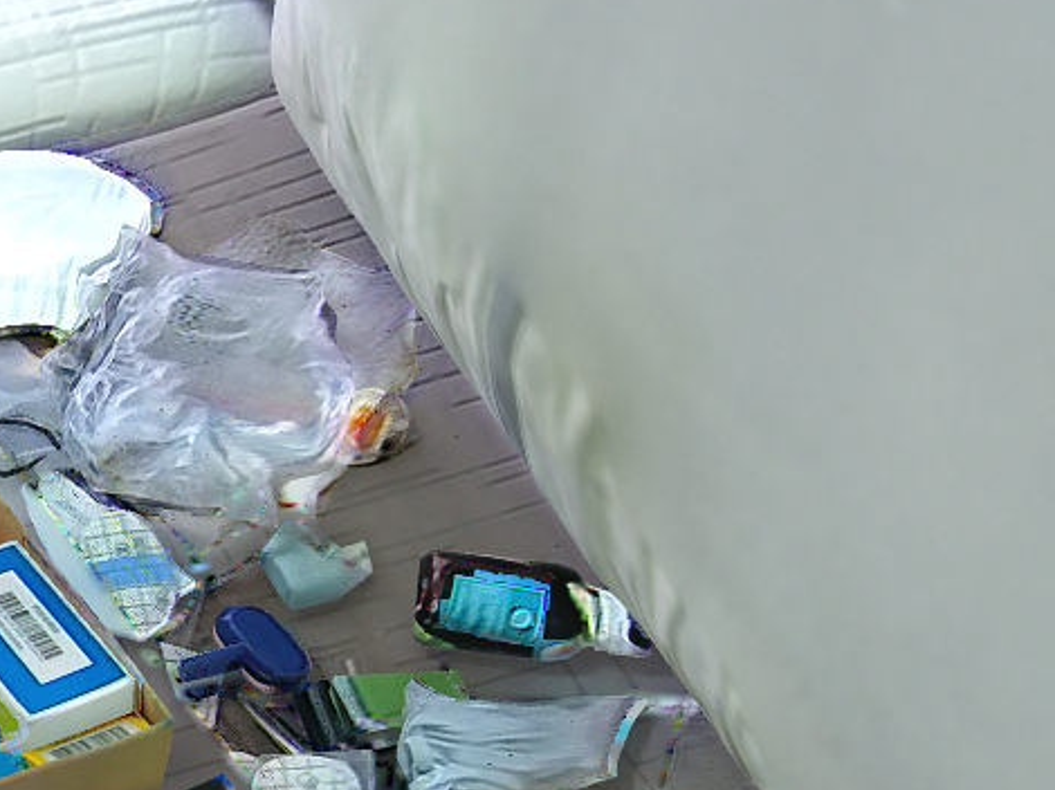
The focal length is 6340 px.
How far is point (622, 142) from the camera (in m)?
2.693
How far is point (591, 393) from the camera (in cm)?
274.0
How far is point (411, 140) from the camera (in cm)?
284.9
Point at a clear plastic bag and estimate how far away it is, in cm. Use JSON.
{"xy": [189, 407], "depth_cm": 288.6}
